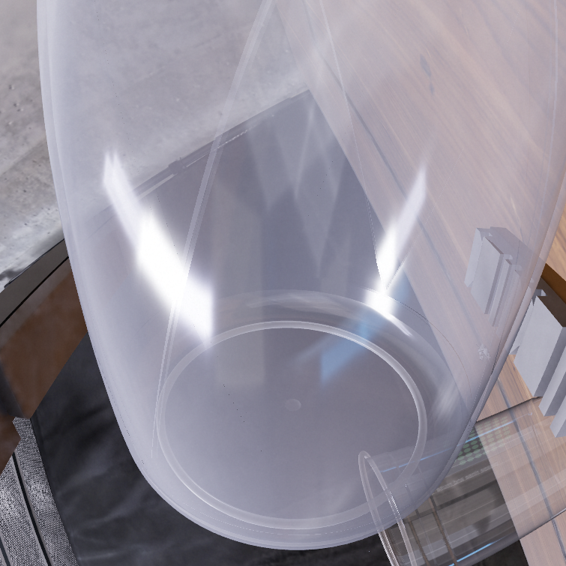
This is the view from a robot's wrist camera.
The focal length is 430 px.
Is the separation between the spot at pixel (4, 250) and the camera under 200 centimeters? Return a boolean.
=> true
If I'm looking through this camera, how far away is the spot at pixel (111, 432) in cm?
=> about 76.7 centimeters
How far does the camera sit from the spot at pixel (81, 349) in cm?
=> about 83.7 centimeters
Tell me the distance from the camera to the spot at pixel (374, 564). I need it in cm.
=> about 56.9 centimeters
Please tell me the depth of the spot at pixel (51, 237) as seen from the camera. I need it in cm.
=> about 105.0 centimeters
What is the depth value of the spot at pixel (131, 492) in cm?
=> about 72.1 centimeters
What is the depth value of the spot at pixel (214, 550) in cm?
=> about 64.7 centimeters
